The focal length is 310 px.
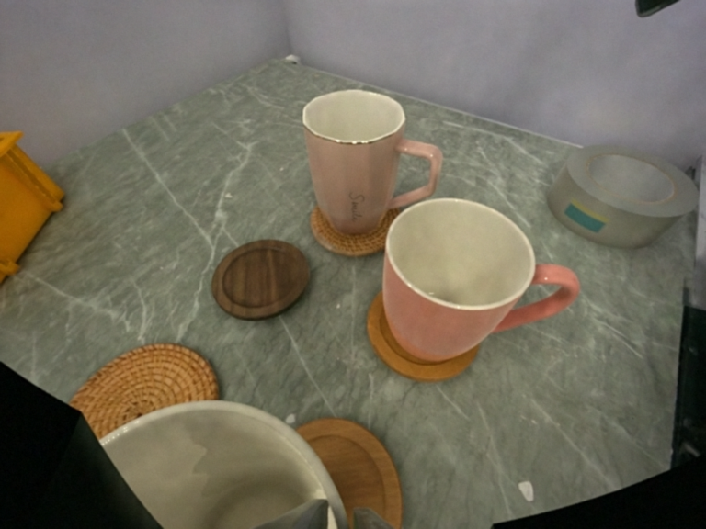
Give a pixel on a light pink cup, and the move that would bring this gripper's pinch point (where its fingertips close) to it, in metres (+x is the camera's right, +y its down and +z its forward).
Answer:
[358, 147], offset (0.008, -0.153, 0.141)

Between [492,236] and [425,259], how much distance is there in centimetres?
5.6

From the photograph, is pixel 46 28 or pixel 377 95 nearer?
pixel 377 95

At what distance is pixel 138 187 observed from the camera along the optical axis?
388 mm

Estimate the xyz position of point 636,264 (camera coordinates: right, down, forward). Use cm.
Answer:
(27.8, 0.0, 30.5)

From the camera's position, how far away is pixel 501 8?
0.43m

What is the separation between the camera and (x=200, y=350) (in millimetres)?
258

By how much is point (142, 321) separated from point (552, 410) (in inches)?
13.31

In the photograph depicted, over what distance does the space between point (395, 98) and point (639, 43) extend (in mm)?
311

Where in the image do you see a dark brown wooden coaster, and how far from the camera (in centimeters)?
[264,287], 28.7 centimeters

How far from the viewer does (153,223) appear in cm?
34.9

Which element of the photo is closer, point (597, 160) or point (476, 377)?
point (476, 377)

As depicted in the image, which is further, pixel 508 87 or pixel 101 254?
pixel 508 87

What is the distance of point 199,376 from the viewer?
23.8 cm

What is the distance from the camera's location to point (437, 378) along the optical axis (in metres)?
0.23

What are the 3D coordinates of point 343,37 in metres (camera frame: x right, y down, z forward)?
(-0.018, -0.428, 0.586)

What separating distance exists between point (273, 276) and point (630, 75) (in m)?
0.51

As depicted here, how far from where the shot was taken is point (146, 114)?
50.3 centimetres

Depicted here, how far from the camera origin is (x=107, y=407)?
226 mm
